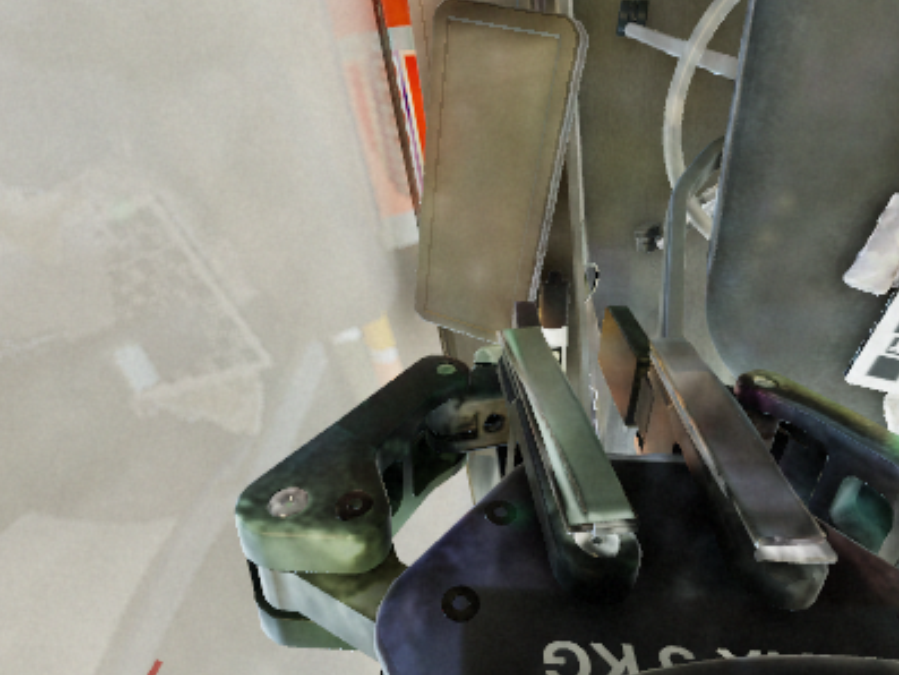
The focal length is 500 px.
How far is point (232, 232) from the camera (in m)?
0.136
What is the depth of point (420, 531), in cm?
25.2
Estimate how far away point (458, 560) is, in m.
0.073
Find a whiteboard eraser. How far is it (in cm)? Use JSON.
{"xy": [499, 62], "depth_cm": 17.0}
